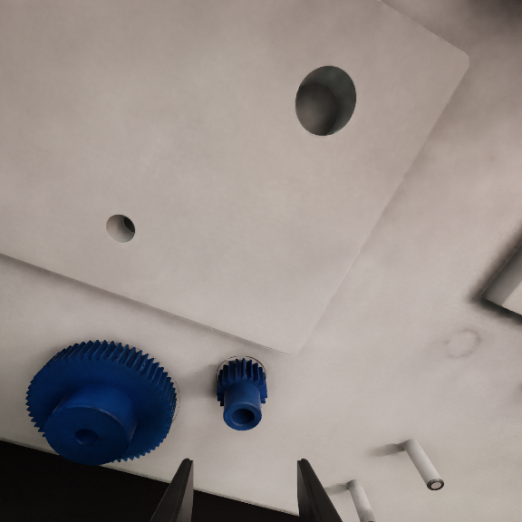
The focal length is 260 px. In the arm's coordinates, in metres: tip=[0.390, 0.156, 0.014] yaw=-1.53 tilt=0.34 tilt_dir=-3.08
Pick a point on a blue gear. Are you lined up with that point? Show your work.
Blue gear: pixel (237, 378)
Spot straight below the gripper: (244, 404)
Gap right in the image ≈ -0.002 m
Gap up in the image ≈ 0.002 m
Image right, in the arm's axes = (cos(yaw), sin(yaw)) = (cos(-1.53), sin(-1.53)) = (0.041, -0.999)
Image up, in the arm's axes = (-sin(yaw), cos(yaw)) = (0.999, 0.041)
Move = gap right × image right + gap up × image up = -0.002 × (0.041, -0.999) + 0.002 × (0.999, 0.041) = (0.002, 0.002) m
Goal = tip + move = (0.390, 0.156) + (0.002, 0.002) = (0.392, 0.158) m
Length of the move = √(0.002² + 0.002²) = 0.003 m
Lined up (within 0.02 m)? 0.003 < 0.02, so yes
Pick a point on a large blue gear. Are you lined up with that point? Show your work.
Large blue gear: pixel (138, 398)
Spot straight below the gripper: (244, 404)
Gap right in the image ≈ -0.044 m
Gap up in the image ≈ -0.008 m (measured parallel to the ground, though from here the point appears above the landing spot)
Image right, in the arm's axes = (cos(yaw), sin(yaw)) = (cos(-1.53), sin(-1.53)) = (0.041, -0.999)
Image up, in the arm's axes = (-sin(yaw), cos(yaw)) = (0.999, 0.041)
Move = gap right × image right + gap up × image up = -0.044 × (0.041, -0.999) + (-0.008) × (0.999, 0.041) = (-0.010, 0.044) m
Goal = tip + move = (0.390, 0.156) + (-0.010, 0.044) = (0.380, 0.200) m
Length of the move = √((-0.010)² + 0.044²) = 0.045 m
Lined up (within 0.02 m)? 0.045 ≥ 0.02, so no
